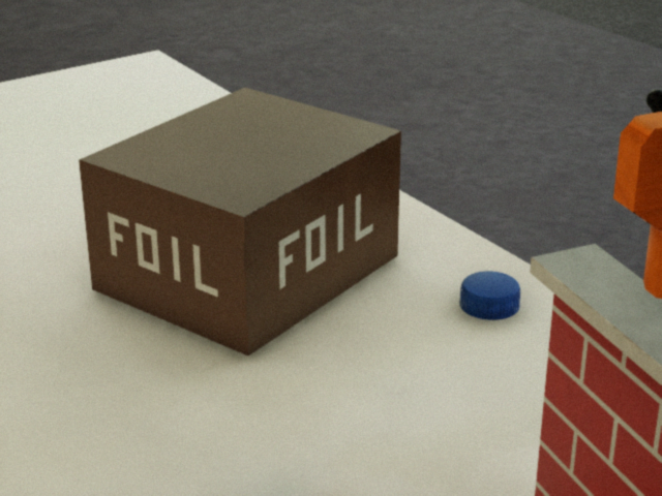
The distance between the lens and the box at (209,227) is 58 cm.
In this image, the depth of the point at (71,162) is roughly 81 cm.
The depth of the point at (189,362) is 60 cm.
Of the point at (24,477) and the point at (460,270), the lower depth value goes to the point at (24,477).
